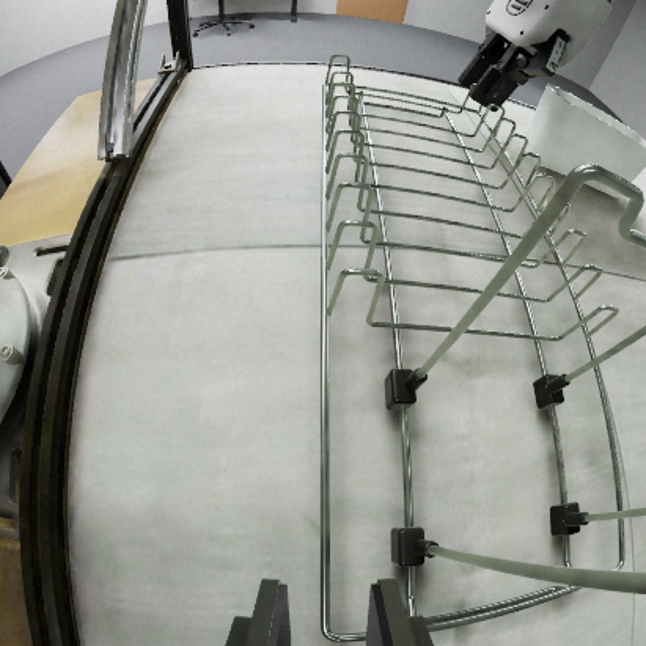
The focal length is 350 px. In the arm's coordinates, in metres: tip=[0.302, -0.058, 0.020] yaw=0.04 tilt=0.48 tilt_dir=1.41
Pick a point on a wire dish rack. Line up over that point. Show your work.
Wire dish rack: pixel (396, 381)
Where the gripper would land: (323, 599)
Gap right in the image ≈ 0.031 m
Gap up in the image ≈ 0.087 m
Image right, in the arm's axes = (cos(yaw), sin(yaw)) = (cos(0.04), sin(0.04)) = (0.999, 0.040)
Image up, in the arm's axes = (-sin(yaw), cos(yaw)) = (-0.040, 0.999)
Move = gap right · image right + gap up · image up = 0.031 · (0.999, 0.040) + 0.087 · (-0.040, 0.999) = (0.027, 0.088) m
Target = tip + move = (0.302, -0.058) + (0.027, 0.088) = (0.329, 0.030) m
Length of the move = √(0.027² + 0.088²) = 0.092 m
Lined up before the move (within 0.02 m)? 0.092 ≥ 0.02, so no
